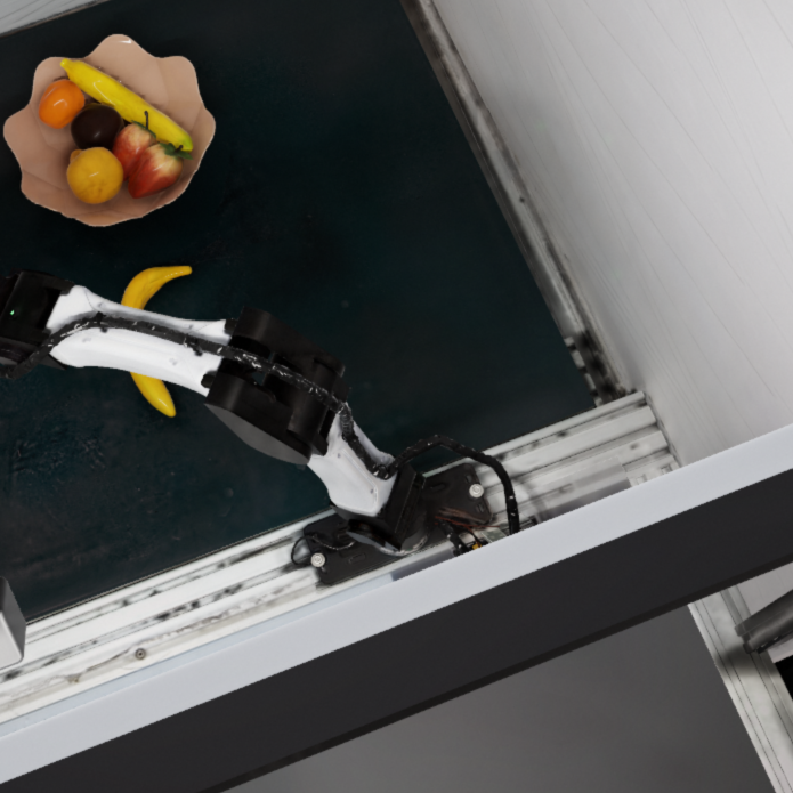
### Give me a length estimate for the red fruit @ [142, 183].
0.07 m

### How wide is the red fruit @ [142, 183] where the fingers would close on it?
0.05 m

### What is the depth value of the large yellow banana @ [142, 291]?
1.70 m

